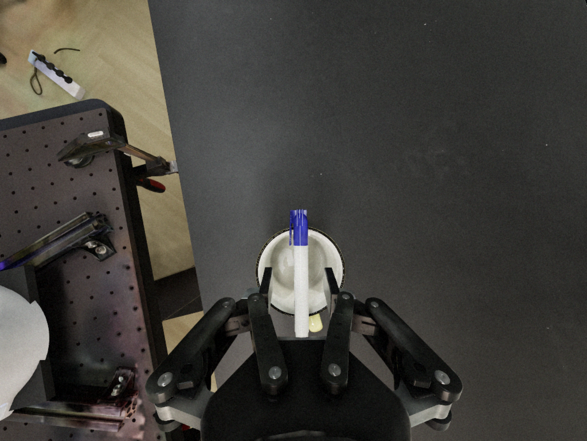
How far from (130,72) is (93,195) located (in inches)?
49.13

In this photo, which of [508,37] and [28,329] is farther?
[508,37]

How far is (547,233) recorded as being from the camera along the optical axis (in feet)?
1.008

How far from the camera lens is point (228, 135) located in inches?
12.40

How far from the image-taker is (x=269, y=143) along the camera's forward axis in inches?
12.37

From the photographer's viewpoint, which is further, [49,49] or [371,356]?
[49,49]

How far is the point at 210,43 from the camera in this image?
32.3 centimetres

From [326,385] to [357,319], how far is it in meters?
0.059

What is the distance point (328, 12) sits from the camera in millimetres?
327

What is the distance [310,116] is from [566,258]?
1.450ft

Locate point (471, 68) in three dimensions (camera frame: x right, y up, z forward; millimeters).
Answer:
(282, 240, 322)

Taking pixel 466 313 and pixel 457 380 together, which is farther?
pixel 466 313

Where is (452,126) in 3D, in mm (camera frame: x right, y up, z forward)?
(247, 146, 316)

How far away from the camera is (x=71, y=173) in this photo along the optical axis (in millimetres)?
308

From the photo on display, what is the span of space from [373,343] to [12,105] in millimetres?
1962

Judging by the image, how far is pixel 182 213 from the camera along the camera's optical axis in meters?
1.060

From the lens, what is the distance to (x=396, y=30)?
1.067ft

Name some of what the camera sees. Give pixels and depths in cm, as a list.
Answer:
- white marker [300, 292]: 20.2 cm
